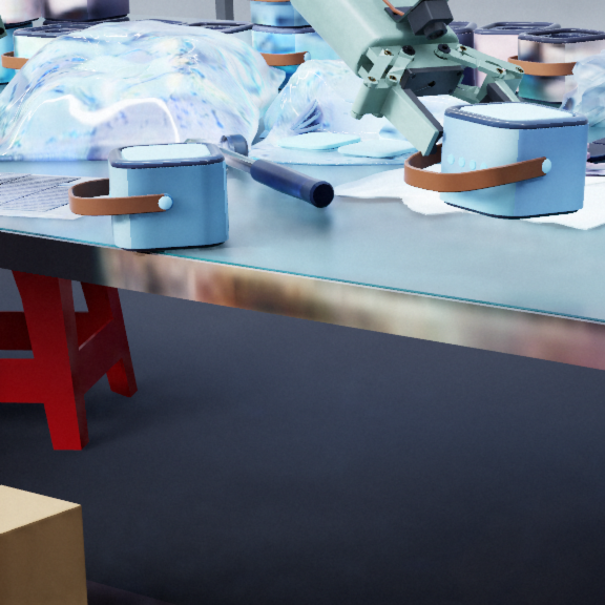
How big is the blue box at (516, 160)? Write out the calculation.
Actual span ≈ 12.3 cm
Edge pixels: (414, 153), (585, 165)
Apparent span = √((585 - 414)² + (165 - 153)²) = 171 px
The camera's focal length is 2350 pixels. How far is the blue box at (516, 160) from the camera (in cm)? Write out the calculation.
Depth = focal length · actual span / apparent span = 2350 · 12.3 / 171 = 169.0 cm
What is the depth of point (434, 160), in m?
1.693
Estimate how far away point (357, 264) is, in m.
1.716
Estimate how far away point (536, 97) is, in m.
2.484
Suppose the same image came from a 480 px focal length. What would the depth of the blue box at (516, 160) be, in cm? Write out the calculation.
Depth = focal length · actual span / apparent span = 480 · 12.3 / 171 = 34.5 cm
